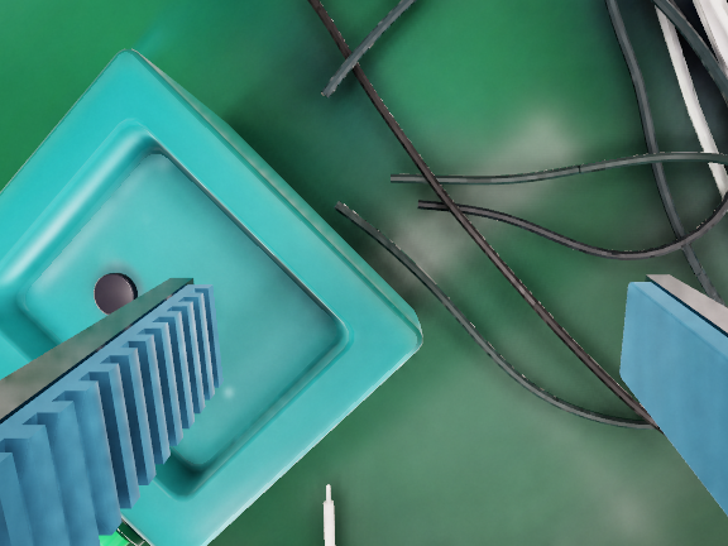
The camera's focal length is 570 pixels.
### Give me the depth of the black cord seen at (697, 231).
17.7cm

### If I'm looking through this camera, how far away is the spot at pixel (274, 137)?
20.5cm

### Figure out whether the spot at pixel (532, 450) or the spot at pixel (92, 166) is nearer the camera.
the spot at pixel (92, 166)

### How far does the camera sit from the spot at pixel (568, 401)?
19.7cm

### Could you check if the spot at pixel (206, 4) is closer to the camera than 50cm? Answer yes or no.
yes

